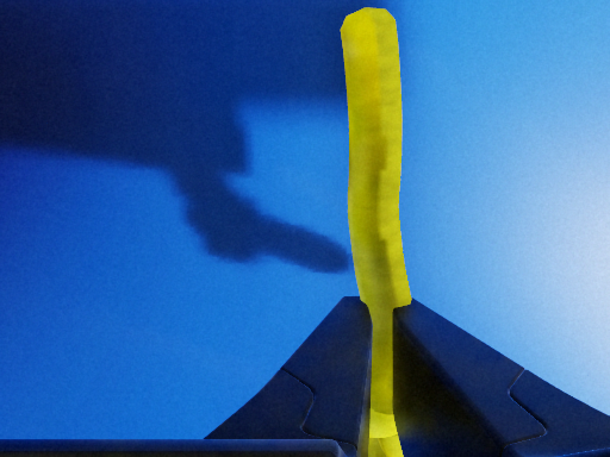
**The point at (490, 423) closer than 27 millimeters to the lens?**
no

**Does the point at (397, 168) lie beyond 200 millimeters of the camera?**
no

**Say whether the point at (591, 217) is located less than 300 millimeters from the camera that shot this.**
yes

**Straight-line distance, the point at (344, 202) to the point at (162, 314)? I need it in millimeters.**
55 millimeters

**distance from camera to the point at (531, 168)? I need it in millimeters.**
139 millimeters

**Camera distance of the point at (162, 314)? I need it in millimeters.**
154 millimeters

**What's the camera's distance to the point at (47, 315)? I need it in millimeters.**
155 millimeters

